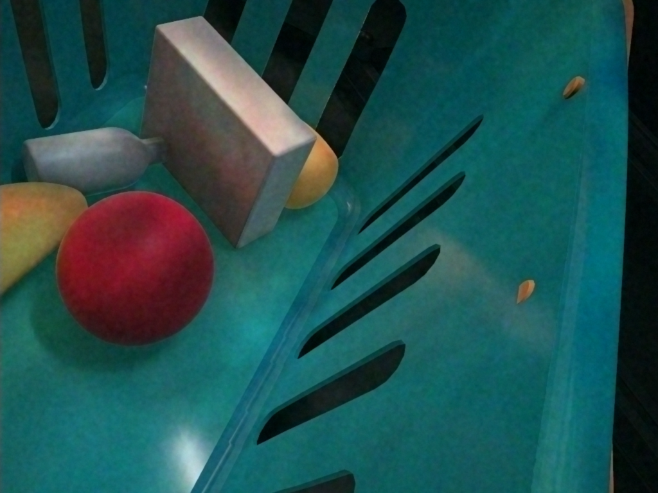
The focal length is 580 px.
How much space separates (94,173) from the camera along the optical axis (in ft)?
0.651

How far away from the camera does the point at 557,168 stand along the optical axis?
118mm

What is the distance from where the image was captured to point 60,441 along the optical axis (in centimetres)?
16.5

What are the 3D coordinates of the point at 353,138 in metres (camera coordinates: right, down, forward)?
(0.011, -0.046, 0.248)

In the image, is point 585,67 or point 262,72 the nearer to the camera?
point 585,67

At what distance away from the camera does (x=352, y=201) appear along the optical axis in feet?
0.844

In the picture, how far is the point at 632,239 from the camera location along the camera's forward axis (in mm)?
331

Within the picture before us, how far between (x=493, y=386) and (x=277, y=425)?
0.393ft

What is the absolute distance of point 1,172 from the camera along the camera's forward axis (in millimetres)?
200

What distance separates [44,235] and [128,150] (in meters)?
0.046

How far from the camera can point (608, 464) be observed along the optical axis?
7.0 cm

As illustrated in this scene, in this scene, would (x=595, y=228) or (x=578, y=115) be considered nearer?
(x=595, y=228)

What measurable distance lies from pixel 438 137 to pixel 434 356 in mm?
124

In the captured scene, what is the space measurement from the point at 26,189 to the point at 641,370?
270 mm

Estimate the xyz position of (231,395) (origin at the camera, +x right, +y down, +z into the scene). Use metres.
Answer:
(-0.032, 0.049, 0.190)

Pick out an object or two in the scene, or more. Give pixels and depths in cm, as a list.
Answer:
- toy bottle (114,152): 20.2 cm
- red fruit (136,248): 15.6 cm
- white rectangular block (255,142): 18.5 cm

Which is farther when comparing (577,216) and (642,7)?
(642,7)

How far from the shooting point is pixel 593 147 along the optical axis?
11.3 centimetres
